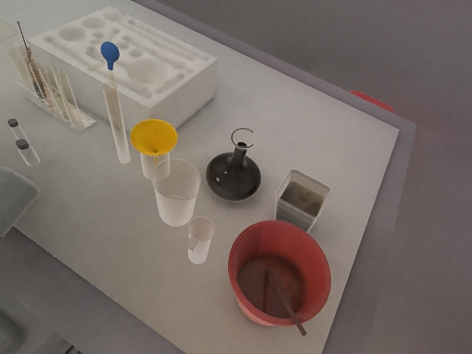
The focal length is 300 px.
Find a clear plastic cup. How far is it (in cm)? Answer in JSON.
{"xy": [197, 255], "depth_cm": 66.6}
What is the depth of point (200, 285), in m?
0.68
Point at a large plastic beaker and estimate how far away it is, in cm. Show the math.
Pixel: (174, 174)
Edge pixels: (176, 159), (176, 226)
Apparent span = 226 - 159 = 67 px
True span ≈ 16.7 cm
Depth = focal length × true span / apparent span = 300 × 16.7 / 67 = 74.8 cm
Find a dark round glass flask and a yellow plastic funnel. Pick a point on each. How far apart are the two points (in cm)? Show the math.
Dark round glass flask: at (238, 184), depth ≈ 77.6 cm
Yellow plastic funnel: at (161, 144), depth ≈ 78.8 cm
Gap across the image ≈ 22.7 cm
Depth gap = 78.8 - 77.6 = 1.2 cm
Straight-line distance = √(gap across the image² + depth gap²) = √(22.7² + 1.2²) = 22.7 cm
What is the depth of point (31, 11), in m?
1.22
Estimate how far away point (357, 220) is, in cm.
86.0
